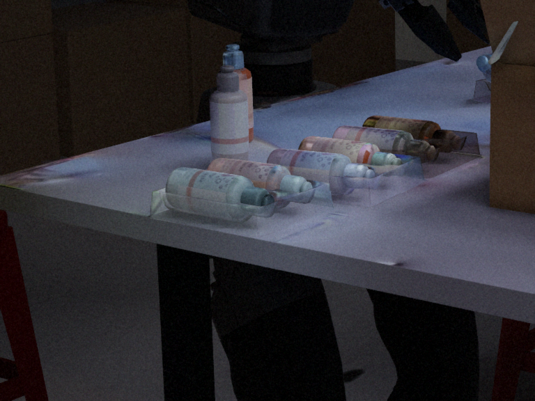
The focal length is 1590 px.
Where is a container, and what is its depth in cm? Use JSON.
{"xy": [207, 214], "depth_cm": 102.1}
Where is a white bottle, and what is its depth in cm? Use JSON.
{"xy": [233, 120], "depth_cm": 116.7}
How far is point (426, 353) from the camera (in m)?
1.680
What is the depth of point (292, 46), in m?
1.581
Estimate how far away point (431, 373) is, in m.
1.683
